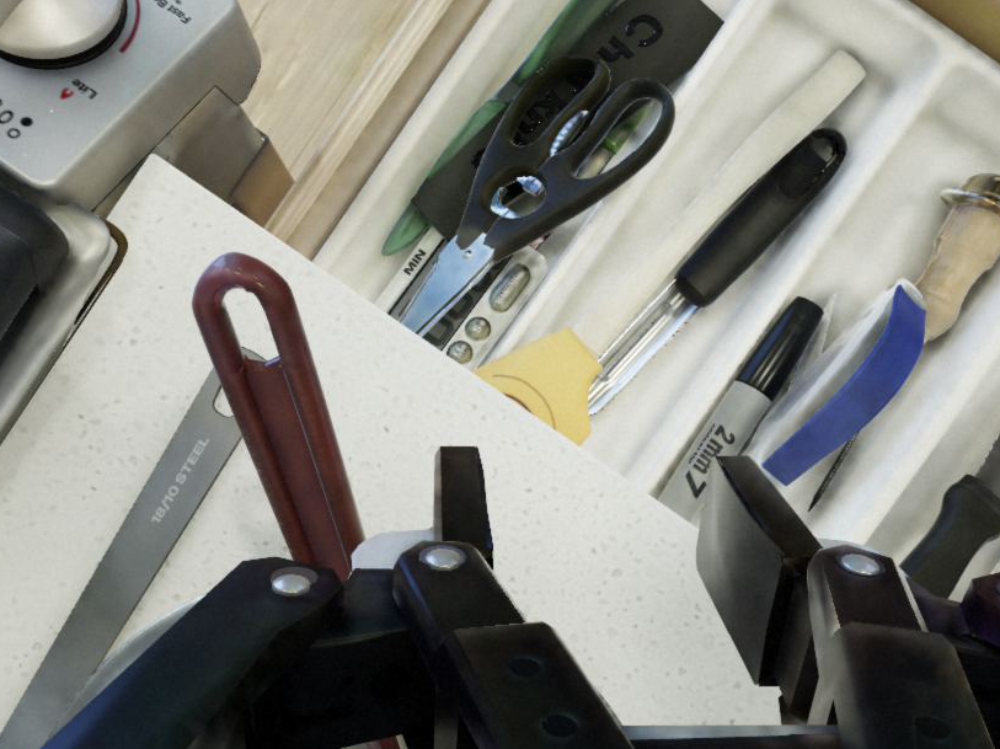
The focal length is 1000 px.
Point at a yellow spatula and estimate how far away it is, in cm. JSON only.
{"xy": [557, 388], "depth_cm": 46.1}
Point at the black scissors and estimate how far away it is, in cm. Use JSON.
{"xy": [458, 273], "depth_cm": 46.6}
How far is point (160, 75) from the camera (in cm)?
34.8
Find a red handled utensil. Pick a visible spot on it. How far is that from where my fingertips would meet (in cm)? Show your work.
Where the fingertips would meet: pixel (583, 497), depth ~ 17.2 cm
Red handled utensil: pixel (308, 450), depth ~ 22.0 cm
Forward = object depth - fingertip depth = 22.0 - 17.2 = 4.8 cm
Right of the fingertips ~ -5.6 cm
Down from the fingertips ~ -1.1 cm
Total distance = sqrt(forward**2 + right**2 + down**2) = sqrt(4.8**2 + (-5.6)**2 + (-1.1)**2) = 7.5 cm
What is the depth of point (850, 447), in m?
0.503
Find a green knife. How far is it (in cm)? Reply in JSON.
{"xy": [563, 26], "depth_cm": 50.1}
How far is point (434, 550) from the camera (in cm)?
12.4
